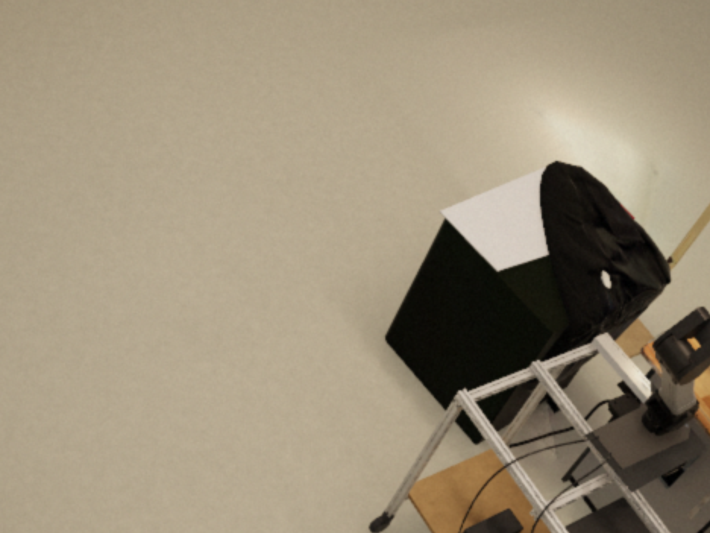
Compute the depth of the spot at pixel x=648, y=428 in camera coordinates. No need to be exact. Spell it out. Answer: Eight feet
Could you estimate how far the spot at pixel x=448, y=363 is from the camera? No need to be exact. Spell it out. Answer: Ten feet
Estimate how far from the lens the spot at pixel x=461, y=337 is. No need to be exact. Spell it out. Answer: Nine feet
